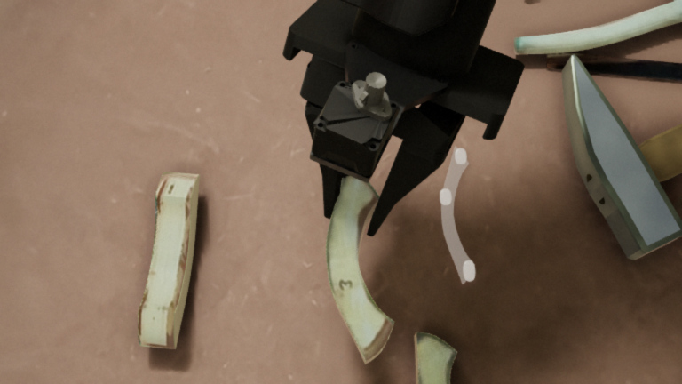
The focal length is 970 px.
1. Depth reading at the steel hammer near x=634, y=226? Report lengths in centimetres. Just the number.
52.5
2. Which is at a greater distance from the camera, the curved numbered block near x=372, y=330 or the clear curved plastic strip near x=450, y=234?
clear curved plastic strip
3. Less than 90 centimeters from the camera: is that where the point at x=427, y=137 is? Yes or no?
yes
4. Give the range difference of the point at x=391, y=191 relative to the point at x=346, y=152. Report lengths in centimetres. Just the number.
9.7
5. How much distance lies between the clear curved plastic strip near x=450, y=234 and the steel hammer near x=634, y=226, point to point? Report lengths in centimetres. Just the number.
10.0
